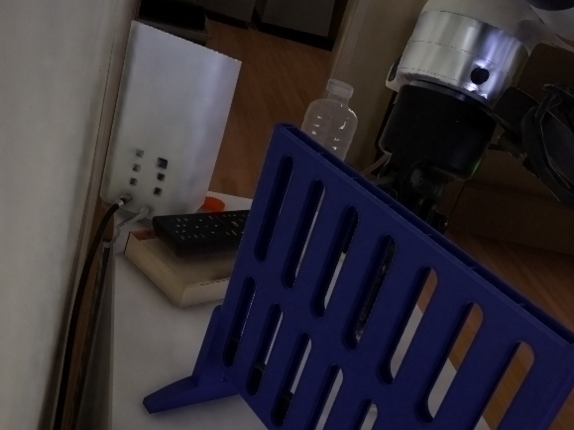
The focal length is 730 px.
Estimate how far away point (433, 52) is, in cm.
51.7
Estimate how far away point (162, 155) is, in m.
0.789
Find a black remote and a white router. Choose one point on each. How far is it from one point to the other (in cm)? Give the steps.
Black remote: pixel (226, 232), depth ≈ 76.4 cm
White router: pixel (191, 118), depth ≈ 76.3 cm
Gap across the image ≈ 12.4 cm
Depth gap = 76.4 - 76.3 = 0.1 cm
Total distance = √(gap across the image² + depth gap²) = √(12.4² + 0.1²) = 12.4 cm
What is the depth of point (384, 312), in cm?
42.7
